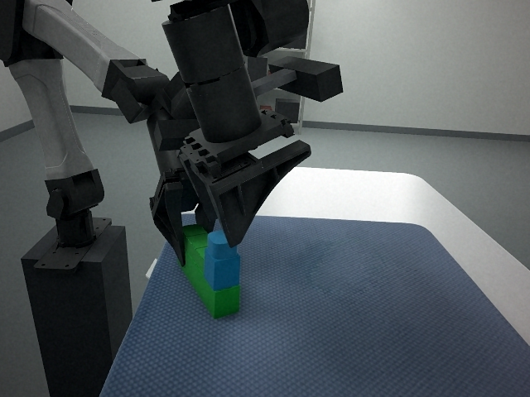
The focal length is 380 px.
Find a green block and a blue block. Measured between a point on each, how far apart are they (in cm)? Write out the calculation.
Green block: at (195, 242), depth: about 48.1 cm
Blue block: at (226, 272), depth: about 42.4 cm
Difference across the image: about 5.3 cm
Depth difference = 48.1 - 42.4 = 5.7 cm
Total distance = sqrt(difference across the image^2 + depth difference^2) = sqrt(5.3^2 + 5.7^2) = 7.8 cm
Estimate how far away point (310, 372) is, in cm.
37.8
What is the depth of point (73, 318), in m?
0.733
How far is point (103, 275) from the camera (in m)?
0.703
